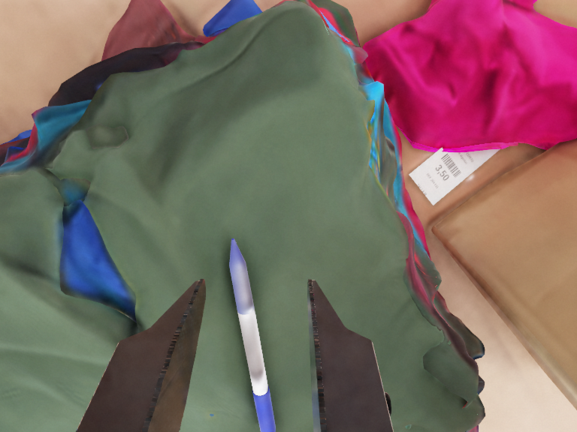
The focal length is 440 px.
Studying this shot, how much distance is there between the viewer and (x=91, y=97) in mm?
316

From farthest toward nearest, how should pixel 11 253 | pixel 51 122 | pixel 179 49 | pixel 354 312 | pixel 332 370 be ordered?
pixel 179 49, pixel 354 312, pixel 51 122, pixel 11 253, pixel 332 370

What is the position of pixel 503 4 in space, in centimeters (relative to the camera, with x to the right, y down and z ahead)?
(17.6, -17.3, 35.6)

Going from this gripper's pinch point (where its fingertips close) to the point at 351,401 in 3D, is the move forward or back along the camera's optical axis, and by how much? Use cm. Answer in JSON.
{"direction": "back", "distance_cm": 5.0}

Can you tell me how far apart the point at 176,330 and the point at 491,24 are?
0.344 metres

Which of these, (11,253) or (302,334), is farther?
(302,334)

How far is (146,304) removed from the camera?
236 millimetres

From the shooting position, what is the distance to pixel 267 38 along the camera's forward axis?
0.239 m

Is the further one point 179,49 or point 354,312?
point 179,49

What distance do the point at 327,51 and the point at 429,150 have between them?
248mm

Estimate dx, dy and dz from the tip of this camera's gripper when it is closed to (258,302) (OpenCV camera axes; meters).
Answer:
(-0.009, 0.031, 0.128)

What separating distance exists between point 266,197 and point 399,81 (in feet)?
0.691

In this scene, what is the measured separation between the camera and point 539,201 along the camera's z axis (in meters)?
0.411

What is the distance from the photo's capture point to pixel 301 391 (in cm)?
30.5

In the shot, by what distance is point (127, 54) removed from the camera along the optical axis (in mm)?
316

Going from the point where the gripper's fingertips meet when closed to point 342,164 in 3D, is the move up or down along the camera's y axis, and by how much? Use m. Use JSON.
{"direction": "up", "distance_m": 0.051}

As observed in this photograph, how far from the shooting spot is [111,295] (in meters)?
0.251

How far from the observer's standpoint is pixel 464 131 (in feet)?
1.424

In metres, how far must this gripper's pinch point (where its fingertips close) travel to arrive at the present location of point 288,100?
0.124

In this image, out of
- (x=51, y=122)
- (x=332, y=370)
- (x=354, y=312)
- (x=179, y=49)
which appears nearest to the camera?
(x=332, y=370)

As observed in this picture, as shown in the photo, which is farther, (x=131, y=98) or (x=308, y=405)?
(x=308, y=405)

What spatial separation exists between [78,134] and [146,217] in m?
0.064

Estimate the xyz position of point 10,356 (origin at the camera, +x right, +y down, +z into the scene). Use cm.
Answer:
(-16.9, 8.6, 26.6)

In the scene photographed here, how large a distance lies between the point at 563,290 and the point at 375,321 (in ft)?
0.500

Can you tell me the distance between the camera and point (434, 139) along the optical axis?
1.440 ft

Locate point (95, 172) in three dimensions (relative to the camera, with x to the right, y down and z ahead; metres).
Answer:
(-0.106, -0.024, 0.238)

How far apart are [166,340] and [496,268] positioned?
1.207ft
